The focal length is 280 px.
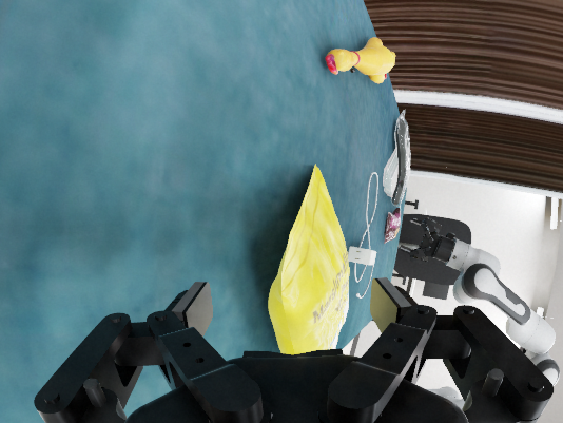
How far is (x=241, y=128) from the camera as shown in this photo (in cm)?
20.4

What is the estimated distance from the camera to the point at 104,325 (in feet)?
0.281

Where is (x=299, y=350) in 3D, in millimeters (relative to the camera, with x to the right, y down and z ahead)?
(17, 131, 243)

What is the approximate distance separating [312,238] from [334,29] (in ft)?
0.942

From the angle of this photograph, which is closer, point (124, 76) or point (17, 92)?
point (17, 92)

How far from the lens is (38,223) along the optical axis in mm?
92

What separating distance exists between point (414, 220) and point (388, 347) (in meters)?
0.837

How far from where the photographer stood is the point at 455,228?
1.611 m

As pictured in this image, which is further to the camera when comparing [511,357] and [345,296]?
[345,296]

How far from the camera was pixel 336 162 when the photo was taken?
38.2cm

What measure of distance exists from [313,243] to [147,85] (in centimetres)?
18.0

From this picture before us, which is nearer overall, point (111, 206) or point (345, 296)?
point (111, 206)

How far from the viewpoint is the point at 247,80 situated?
0.199m

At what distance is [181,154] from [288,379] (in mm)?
137

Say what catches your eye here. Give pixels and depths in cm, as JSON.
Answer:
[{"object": "clear plastic pack", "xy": [388, 169], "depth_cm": 69.0}, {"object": "white charger brick", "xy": [364, 254], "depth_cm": 47.5}, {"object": "yellow rubber chicken", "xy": [374, 51], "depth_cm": 37.4}, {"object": "yellow marshmallow bag", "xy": [293, 293], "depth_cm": 20.2}]

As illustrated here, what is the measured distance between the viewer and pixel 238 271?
22.6cm

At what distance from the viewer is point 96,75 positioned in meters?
0.103

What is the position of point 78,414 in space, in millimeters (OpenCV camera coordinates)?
(-54, 54, 47)
